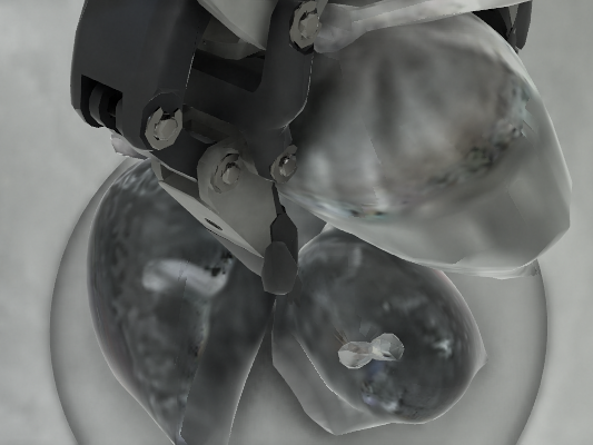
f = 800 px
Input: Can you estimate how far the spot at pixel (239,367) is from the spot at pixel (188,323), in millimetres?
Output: 47
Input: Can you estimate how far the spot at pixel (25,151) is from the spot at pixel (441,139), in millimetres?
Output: 253
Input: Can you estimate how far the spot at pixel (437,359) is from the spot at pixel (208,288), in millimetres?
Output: 96
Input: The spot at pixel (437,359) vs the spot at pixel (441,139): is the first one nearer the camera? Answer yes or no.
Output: No
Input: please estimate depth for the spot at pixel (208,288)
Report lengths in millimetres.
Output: 326
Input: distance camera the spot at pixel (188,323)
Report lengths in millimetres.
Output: 323
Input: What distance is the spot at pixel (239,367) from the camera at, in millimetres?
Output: 359
